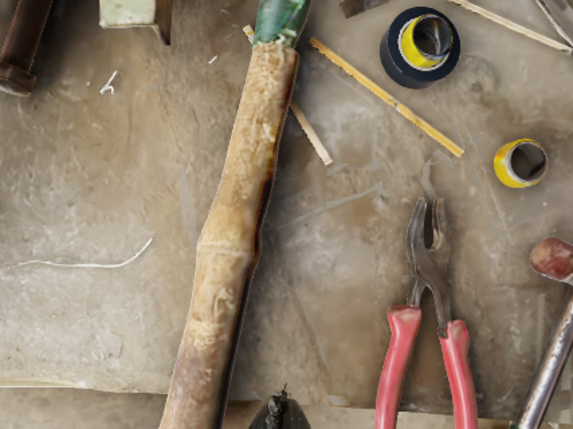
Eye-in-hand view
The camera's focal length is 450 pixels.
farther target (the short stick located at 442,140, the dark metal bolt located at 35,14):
The short stick
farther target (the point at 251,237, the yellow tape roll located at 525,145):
The yellow tape roll located at 525,145
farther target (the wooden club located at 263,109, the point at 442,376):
The point at 442,376
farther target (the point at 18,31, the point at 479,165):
The point at 479,165
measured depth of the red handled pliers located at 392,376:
31 cm
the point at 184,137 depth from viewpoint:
32 cm
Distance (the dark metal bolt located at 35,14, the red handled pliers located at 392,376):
34 cm
